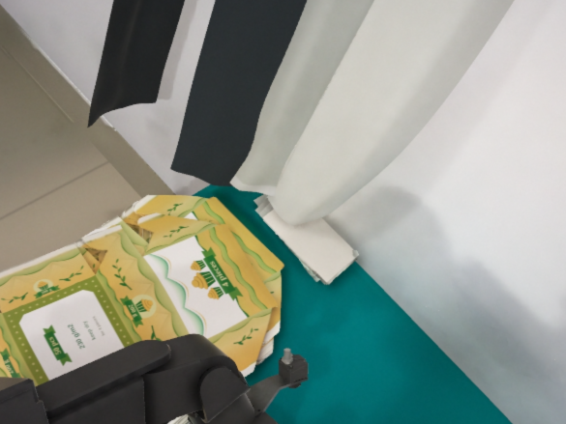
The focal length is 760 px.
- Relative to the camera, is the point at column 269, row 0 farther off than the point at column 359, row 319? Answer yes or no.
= No.
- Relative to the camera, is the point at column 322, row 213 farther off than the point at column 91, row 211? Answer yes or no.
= No.
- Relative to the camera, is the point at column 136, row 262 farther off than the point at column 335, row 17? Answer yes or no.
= Yes.
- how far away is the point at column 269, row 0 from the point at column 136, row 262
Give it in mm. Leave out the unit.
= 373
